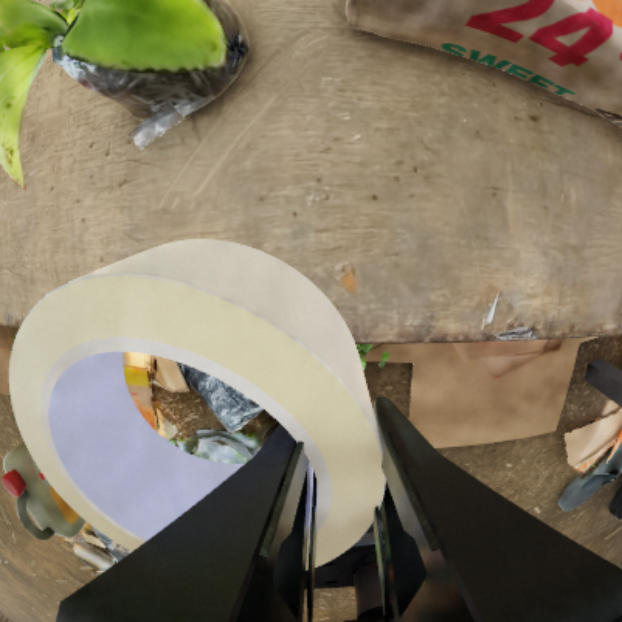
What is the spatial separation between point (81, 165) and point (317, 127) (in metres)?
0.17

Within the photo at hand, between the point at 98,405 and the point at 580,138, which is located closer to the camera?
the point at 98,405

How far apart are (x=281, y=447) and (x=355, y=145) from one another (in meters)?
0.18

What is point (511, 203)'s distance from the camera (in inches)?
7.46

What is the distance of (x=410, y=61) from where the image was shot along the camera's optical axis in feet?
0.55

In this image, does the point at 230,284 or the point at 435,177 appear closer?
the point at 230,284

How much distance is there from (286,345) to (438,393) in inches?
21.54

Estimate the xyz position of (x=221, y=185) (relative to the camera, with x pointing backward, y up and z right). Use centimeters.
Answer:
(-19.6, 7.7, -5.6)

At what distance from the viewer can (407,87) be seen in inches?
6.85

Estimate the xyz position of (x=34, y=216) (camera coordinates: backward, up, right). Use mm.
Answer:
(-205, 72, -224)

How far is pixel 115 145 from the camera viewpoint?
0.624 ft

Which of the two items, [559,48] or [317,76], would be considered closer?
[559,48]

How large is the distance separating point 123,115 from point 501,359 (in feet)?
1.93

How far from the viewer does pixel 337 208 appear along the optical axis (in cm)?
19.7

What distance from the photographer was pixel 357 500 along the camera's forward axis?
0.07 m

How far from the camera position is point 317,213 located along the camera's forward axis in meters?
0.20

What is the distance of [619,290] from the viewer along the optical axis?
200 mm

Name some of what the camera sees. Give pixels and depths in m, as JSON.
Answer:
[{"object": "potted plant", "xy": [127, 47], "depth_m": 0.082}, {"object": "clear packing tape roll", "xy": [82, 456], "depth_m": 0.087}]
